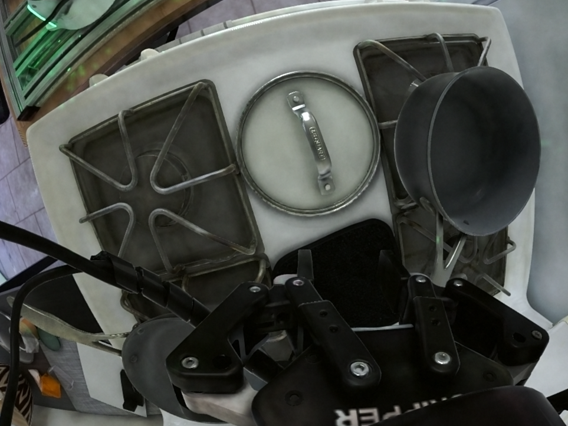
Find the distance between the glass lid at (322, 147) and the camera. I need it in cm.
26.8 cm
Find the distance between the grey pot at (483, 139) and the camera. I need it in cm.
28.6 cm
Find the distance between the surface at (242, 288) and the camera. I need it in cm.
11.4 cm
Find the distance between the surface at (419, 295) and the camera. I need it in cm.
10.4 cm
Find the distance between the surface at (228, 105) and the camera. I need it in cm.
30.0 cm
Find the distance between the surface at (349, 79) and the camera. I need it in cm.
30.1 cm
